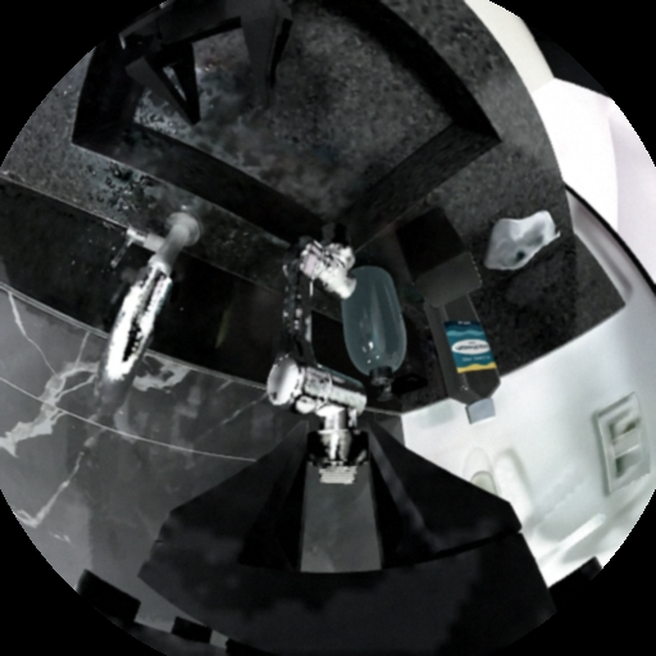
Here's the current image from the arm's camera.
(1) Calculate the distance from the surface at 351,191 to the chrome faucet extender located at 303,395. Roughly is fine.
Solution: 35 centimetres.
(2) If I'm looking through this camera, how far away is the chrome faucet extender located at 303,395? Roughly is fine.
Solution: 8 centimetres.
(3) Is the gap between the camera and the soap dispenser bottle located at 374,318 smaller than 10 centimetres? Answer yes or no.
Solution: No.
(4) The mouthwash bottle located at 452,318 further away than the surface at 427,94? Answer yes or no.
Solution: Yes.
